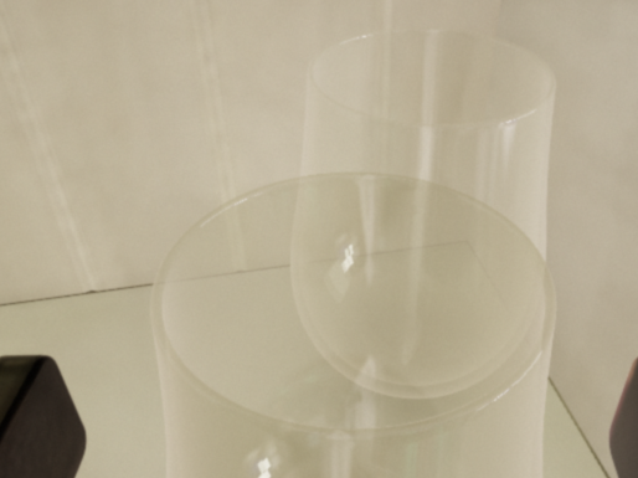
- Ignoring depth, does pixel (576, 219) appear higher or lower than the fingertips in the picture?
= higher
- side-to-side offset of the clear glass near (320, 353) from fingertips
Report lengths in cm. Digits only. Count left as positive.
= +1.1
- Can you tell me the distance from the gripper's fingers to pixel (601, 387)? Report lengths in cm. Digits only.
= 13.1
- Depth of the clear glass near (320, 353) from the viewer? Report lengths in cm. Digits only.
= 18.7
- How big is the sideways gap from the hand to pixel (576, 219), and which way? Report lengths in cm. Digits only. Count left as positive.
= -7.1
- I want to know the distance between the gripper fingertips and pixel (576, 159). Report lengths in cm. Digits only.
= 12.9
